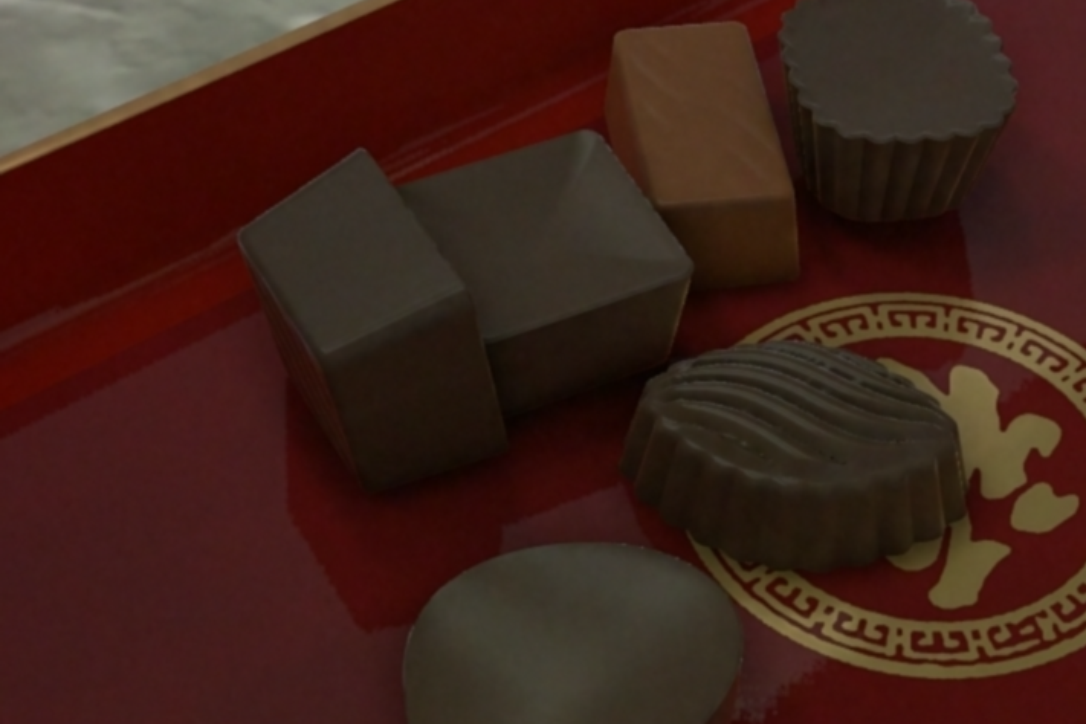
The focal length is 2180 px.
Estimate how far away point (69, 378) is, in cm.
24.4
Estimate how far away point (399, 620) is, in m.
0.224
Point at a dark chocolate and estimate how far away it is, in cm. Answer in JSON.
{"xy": [761, 454], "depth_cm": 22.5}
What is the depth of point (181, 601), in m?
0.224
